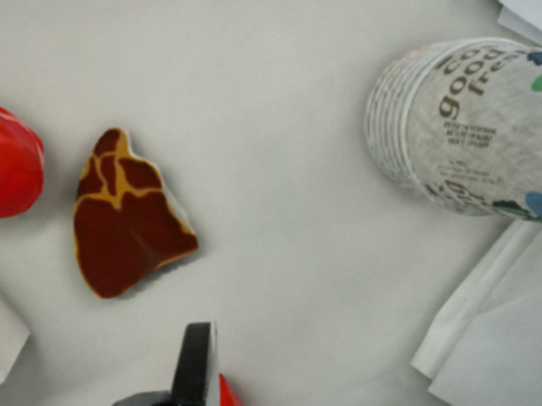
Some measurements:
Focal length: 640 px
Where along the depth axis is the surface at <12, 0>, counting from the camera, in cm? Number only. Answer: 32.9
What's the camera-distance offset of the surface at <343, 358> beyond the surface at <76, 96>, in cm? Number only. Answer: 5.6
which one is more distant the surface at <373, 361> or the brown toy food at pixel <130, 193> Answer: surface at <373, 361>
